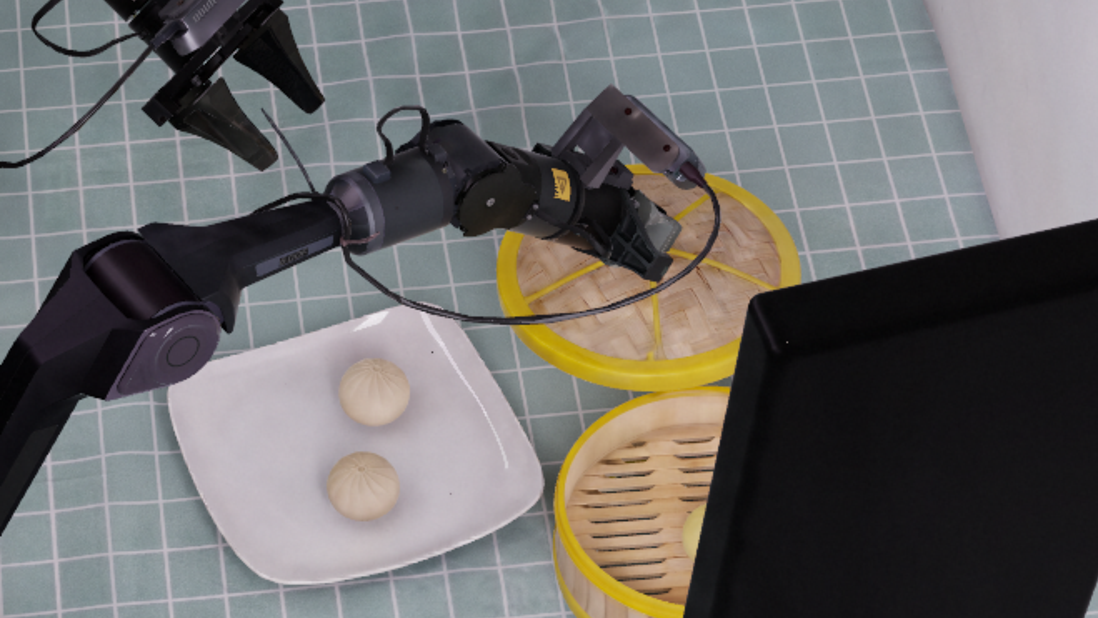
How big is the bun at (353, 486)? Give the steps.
True span ≈ 5.2 cm
Endpoints: (326, 486), (399, 486)
Span in the image = 399 − 326 = 73 px
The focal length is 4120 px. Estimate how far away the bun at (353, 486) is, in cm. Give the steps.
Distance = focal length × true span ÷ span in the image = 4120 × 5.2 ÷ 73 = 293.5 cm
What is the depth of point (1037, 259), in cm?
159.3
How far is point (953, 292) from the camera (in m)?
1.580
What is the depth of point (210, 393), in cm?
302.0
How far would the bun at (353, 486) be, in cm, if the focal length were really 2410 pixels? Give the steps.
Distance = focal length × true span ÷ span in the image = 2410 × 5.2 ÷ 73 = 171.7 cm
